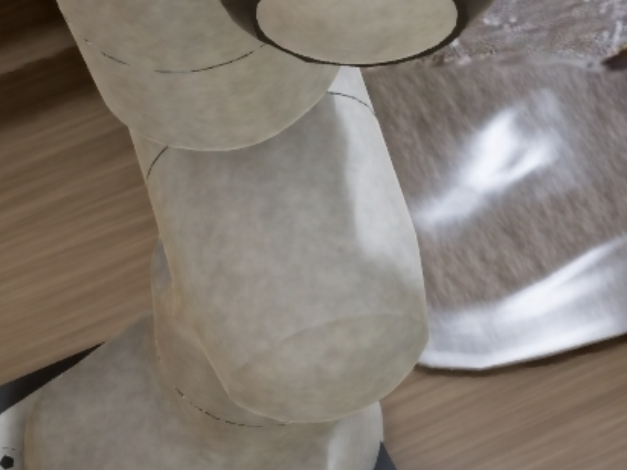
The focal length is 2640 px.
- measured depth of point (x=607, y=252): 1.58 m
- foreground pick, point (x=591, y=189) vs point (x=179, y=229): point (x=179, y=229)
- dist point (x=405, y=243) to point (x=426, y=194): 0.43 m
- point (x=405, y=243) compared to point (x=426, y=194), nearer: point (x=405, y=243)
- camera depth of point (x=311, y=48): 0.88 m
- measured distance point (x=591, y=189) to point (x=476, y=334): 0.12 m
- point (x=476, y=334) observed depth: 1.56 m
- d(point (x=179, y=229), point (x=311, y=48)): 0.30 m
